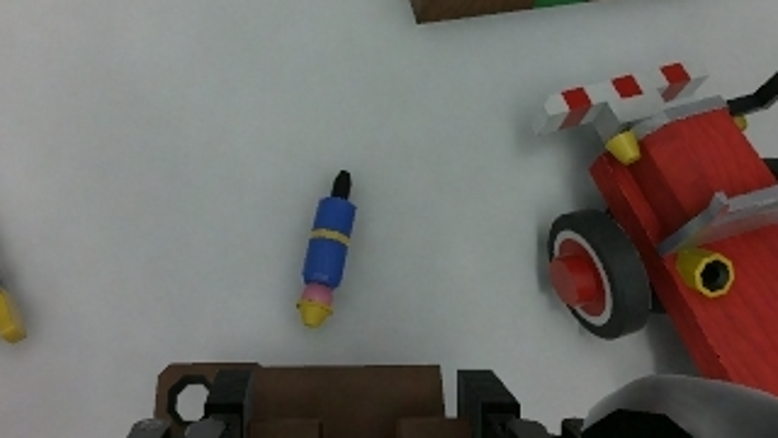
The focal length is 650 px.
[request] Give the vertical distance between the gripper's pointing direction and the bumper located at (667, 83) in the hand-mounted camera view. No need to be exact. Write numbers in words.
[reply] up eight centimetres
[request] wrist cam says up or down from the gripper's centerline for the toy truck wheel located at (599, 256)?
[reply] up
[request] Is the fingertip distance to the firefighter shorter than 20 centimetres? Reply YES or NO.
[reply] YES
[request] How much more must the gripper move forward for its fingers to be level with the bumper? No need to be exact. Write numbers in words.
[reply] twelve centimetres
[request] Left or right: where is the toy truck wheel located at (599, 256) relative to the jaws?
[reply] right
